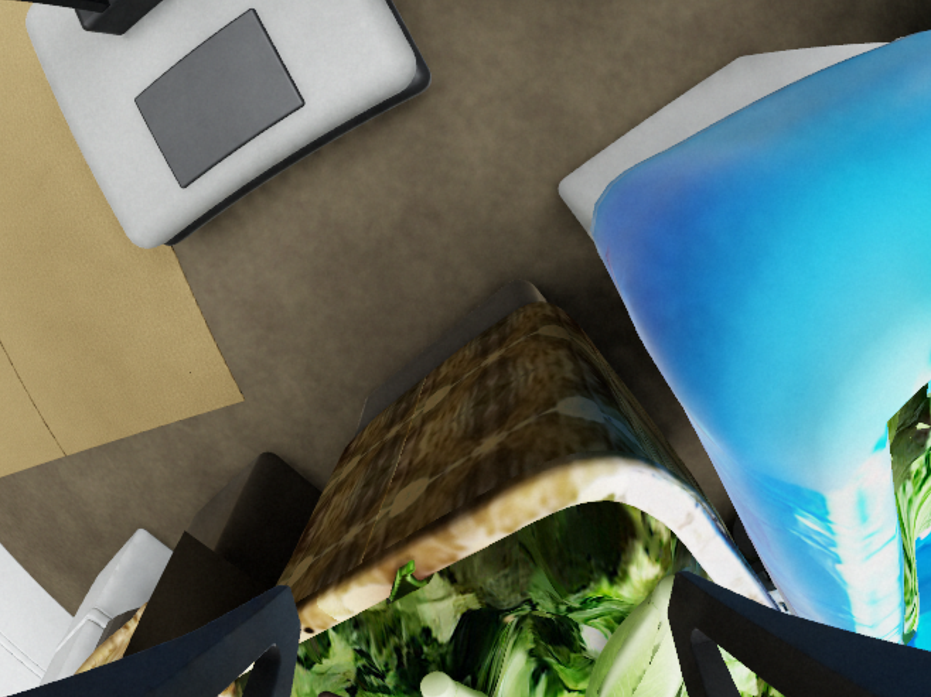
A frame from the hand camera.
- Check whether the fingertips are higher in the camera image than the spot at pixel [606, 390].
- no
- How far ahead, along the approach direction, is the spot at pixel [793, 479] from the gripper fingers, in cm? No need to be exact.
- approximately 7 centimetres
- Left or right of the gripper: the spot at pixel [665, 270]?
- right
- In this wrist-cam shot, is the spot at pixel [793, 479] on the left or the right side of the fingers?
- right
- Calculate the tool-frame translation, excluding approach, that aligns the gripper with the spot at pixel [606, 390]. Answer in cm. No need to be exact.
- 12 centimetres to the right, 7 centimetres down
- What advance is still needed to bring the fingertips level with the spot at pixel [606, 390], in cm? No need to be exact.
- approximately 35 centimetres
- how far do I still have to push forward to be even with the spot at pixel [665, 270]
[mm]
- approximately 118 millimetres
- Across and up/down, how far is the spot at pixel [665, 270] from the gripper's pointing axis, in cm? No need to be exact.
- 8 centimetres to the right, 7 centimetres up
